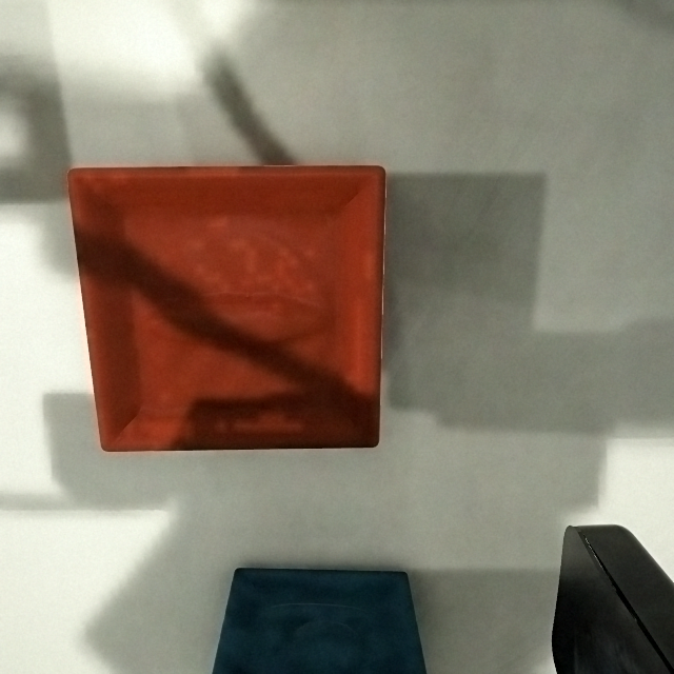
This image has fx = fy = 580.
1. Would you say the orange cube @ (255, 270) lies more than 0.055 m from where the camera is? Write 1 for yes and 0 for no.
1
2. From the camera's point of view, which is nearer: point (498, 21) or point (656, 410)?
point (498, 21)
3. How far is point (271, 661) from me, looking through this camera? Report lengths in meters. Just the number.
0.15
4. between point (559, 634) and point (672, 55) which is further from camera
point (672, 55)
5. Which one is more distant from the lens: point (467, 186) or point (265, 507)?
point (265, 507)
